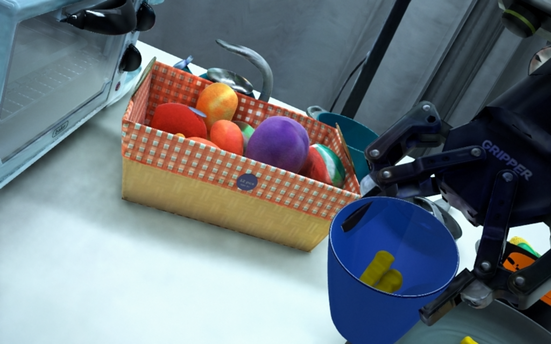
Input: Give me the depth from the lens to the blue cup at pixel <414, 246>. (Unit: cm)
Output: Around 36.9 cm
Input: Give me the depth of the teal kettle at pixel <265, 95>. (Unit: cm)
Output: Around 79.1 cm
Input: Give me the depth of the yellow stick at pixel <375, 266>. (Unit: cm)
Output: Around 37.0 cm
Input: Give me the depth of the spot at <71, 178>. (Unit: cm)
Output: Around 57.8 cm
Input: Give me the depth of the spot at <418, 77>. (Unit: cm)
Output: Around 135.1 cm
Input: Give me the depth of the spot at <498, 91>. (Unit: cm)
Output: Around 145.4 cm
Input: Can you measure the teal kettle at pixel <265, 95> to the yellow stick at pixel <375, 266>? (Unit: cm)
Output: Around 46.2 cm
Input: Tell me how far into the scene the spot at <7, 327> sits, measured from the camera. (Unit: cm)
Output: Around 39.9 cm
